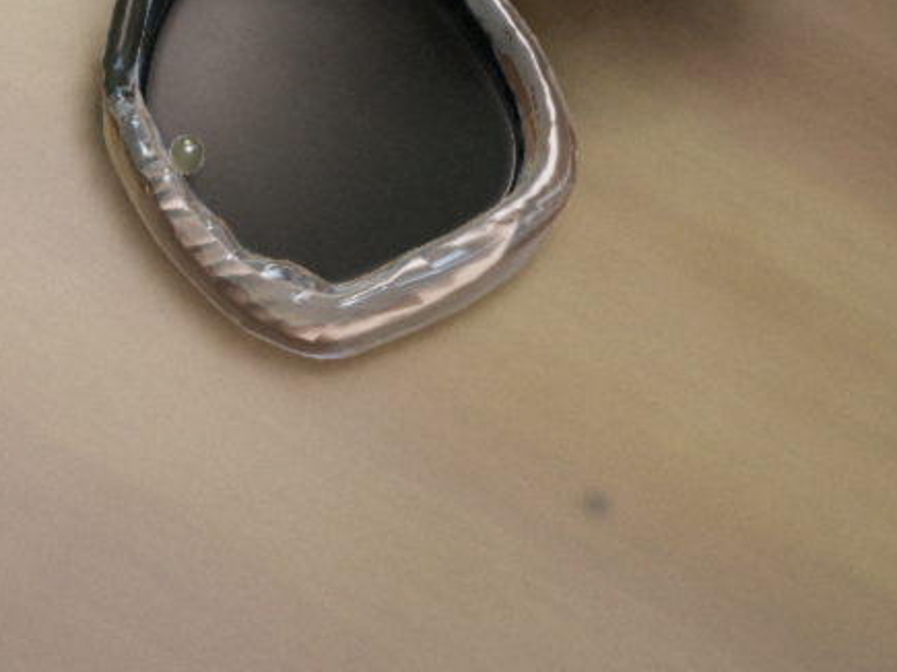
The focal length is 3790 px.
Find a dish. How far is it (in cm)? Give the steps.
Location: (258, 141)
Edges: (103, 105), (573, 121)
Size in pixels = √((573 - 103)² + (121 - 105)²) = 470 px
True size ≈ 7.1 cm
Distance from the camera = focal length · true size / size in pixels = 3790 · 7.1 / 470 = 57.3 cm
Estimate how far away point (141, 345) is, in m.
0.570
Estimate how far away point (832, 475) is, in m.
0.573
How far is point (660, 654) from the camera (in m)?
0.553
